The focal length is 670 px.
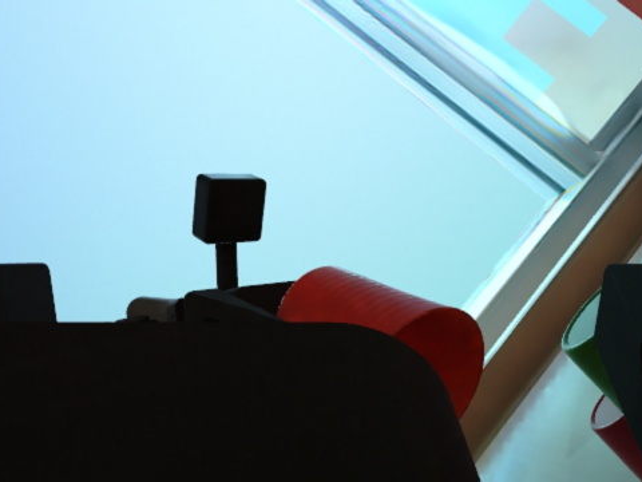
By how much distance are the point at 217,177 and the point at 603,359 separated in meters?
0.33

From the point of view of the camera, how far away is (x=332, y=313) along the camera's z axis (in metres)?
0.30

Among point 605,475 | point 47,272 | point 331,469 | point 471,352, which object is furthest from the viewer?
point 605,475

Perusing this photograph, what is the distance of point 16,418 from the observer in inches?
0.96

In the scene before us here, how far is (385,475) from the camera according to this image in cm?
2.0

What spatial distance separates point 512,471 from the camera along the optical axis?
74.7 cm

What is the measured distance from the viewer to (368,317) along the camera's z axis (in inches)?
11.31

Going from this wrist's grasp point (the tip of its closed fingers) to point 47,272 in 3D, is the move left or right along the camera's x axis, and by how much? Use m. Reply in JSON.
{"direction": "left", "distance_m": 0.045}

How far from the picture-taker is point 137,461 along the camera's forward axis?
2.1cm

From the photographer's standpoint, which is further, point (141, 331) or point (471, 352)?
point (471, 352)

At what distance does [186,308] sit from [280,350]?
13.65 inches

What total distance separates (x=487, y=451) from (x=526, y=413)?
0.07 m

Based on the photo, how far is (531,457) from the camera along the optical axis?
2.404 ft

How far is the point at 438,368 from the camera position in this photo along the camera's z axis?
330 mm

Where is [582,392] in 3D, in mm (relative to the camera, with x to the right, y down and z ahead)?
(287, 167, 741)

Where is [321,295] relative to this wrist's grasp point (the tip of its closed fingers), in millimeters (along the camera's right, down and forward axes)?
(-1, 16, 207)

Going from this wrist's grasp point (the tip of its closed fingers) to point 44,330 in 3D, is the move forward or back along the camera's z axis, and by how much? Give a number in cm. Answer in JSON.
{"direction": "back", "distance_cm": 8.2}

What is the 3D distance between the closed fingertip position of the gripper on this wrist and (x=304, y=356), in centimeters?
8.4

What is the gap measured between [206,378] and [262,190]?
1.326ft

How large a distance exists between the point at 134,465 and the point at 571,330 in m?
0.35

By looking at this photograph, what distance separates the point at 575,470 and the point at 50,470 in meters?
0.68

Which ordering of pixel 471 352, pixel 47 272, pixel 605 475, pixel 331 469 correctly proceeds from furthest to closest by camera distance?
pixel 605 475 > pixel 471 352 > pixel 47 272 > pixel 331 469

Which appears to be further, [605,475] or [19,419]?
[605,475]

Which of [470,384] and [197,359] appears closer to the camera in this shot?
[197,359]

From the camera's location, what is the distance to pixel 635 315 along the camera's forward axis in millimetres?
99

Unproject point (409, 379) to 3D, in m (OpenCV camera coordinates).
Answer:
(0.003, 0.005, 0.026)

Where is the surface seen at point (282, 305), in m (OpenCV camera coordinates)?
(-0.019, 0.033, 0.336)
